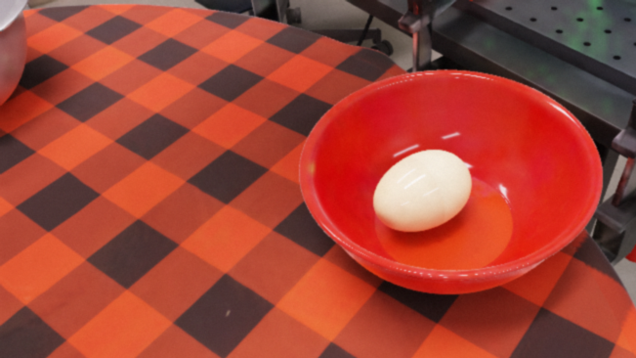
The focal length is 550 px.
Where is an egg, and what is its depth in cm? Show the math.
Position in the image: (417, 189)
Edge pixels: (375, 211), (468, 171)
Apparent size = sqrt((468 - 375)**2 + (211 - 171)**2) = 101 px
True size ~ 5.9 cm
Depth = focal length * true size / apparent size = 550 * 5.9 / 101 = 32.1 cm
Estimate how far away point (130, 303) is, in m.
0.313
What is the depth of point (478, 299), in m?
0.302
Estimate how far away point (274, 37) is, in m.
0.498
